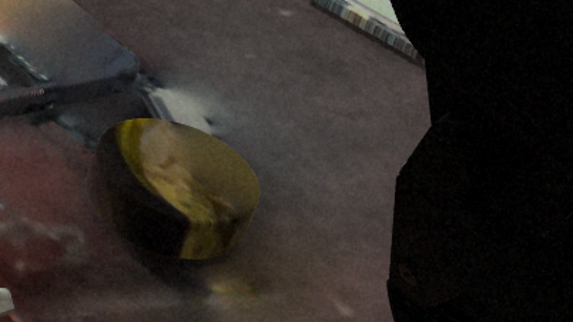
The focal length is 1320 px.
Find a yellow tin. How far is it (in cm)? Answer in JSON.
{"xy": [143, 187], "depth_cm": 27.9}
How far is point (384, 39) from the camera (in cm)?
39.8
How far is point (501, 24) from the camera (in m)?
0.133
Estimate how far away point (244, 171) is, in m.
0.297
